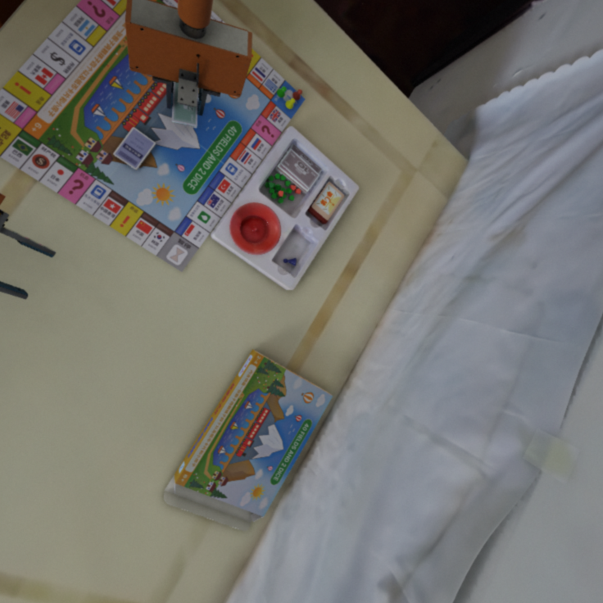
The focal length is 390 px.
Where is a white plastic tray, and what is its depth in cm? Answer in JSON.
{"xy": [297, 238], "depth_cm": 83.6}
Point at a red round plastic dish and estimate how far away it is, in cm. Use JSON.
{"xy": [249, 233], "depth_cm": 77.9}
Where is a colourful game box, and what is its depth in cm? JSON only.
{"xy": [275, 423], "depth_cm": 80.5}
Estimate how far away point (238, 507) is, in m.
0.821
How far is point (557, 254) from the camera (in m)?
0.626
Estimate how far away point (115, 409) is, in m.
0.717
